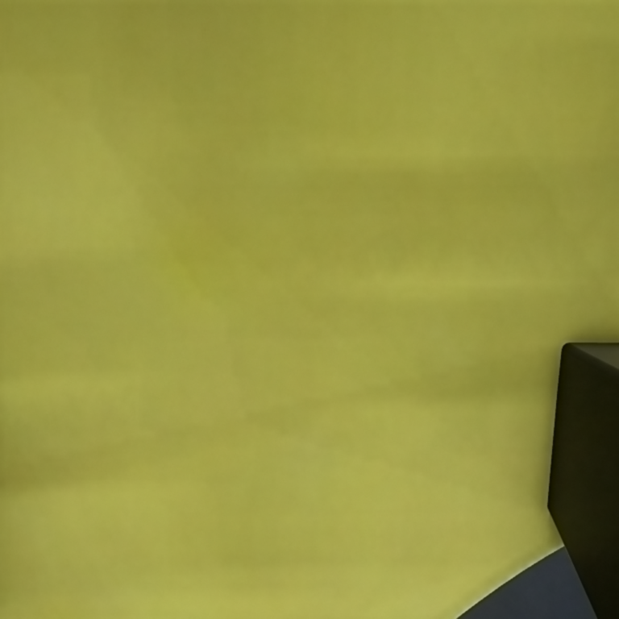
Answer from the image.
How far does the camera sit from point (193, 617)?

0.069 m

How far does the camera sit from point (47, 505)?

0.065 m

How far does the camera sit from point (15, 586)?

0.068 m

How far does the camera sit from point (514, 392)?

0.062 m

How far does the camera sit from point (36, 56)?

0.054 m

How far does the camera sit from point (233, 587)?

0.068 m

